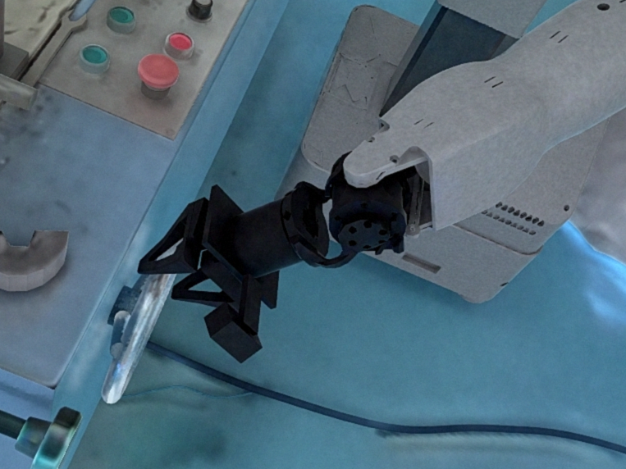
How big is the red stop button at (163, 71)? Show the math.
True span ≈ 4.0 cm
Opposite edges: (137, 71), (178, 71)
Apparent span = 178 - 137 = 41 px
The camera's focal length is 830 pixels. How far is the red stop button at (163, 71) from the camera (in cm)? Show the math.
Depth = focal length * true span / apparent span = 830 * 4.0 / 41 = 81.0 cm
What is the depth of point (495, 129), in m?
0.646
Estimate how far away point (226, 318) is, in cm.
64.2
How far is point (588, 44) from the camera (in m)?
0.696
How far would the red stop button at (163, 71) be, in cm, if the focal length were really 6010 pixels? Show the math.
Depth = focal length * true span / apparent span = 6010 * 4.0 / 41 = 586.3 cm
